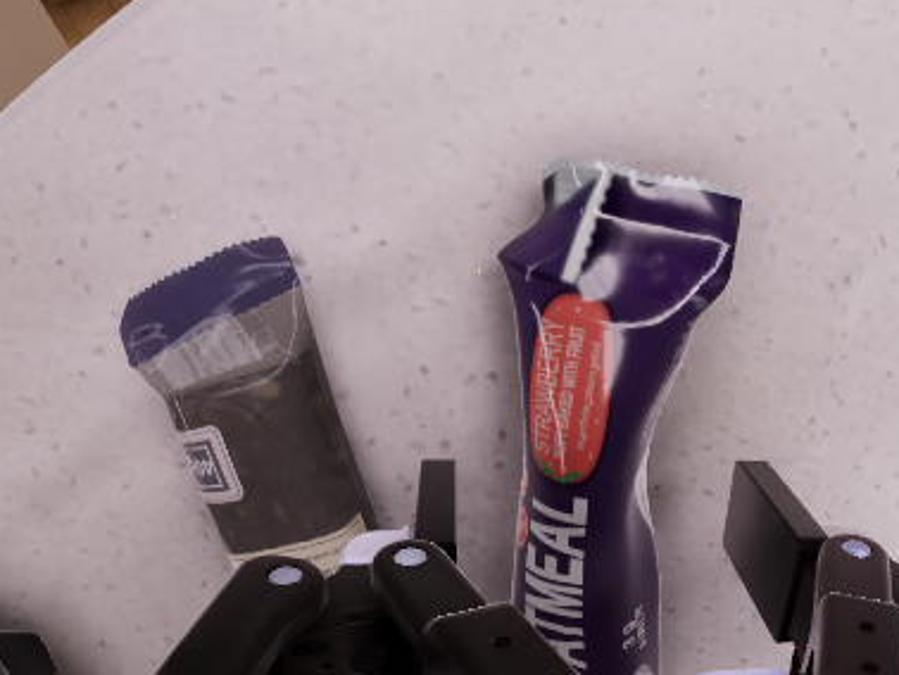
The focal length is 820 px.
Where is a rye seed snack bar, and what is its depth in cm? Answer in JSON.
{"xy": [189, 343], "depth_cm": 17.7}
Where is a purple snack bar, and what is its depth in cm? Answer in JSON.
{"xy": [607, 257], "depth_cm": 15.5}
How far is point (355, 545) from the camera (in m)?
0.134
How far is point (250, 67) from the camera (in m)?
0.167
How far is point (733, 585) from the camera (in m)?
0.204
